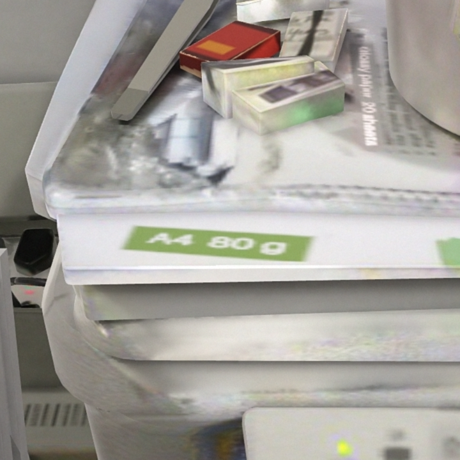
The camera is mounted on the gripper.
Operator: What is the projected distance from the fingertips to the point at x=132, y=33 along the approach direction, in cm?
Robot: 26.9 cm
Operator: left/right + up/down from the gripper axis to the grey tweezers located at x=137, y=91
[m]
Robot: Left by 0.047 m and down by 0.012 m
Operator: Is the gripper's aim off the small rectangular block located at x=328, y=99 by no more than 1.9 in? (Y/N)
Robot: Y
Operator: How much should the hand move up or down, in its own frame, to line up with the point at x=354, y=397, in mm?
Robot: Down by 112 mm
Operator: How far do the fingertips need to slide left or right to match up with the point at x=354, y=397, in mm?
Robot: Right by 25 mm
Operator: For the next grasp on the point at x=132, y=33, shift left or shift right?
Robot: Left
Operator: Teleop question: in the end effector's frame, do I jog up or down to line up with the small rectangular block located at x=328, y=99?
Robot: Down
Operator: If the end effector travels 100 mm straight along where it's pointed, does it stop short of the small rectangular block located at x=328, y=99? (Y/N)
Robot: Y
